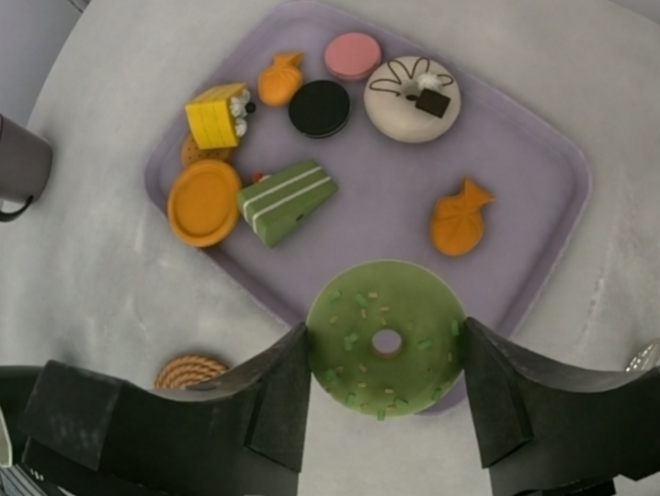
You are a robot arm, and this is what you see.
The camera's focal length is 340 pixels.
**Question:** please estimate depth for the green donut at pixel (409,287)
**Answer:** 125 mm

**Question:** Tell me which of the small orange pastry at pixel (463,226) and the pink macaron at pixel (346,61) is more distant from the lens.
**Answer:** the pink macaron

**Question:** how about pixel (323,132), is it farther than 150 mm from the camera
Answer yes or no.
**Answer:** yes

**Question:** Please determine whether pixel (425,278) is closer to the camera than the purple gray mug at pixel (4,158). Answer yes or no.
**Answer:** yes

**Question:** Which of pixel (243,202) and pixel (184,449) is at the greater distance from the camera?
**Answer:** pixel (243,202)

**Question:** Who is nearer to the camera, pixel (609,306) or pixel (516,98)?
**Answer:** pixel (609,306)

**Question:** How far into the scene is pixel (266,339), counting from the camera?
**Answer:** 236 mm

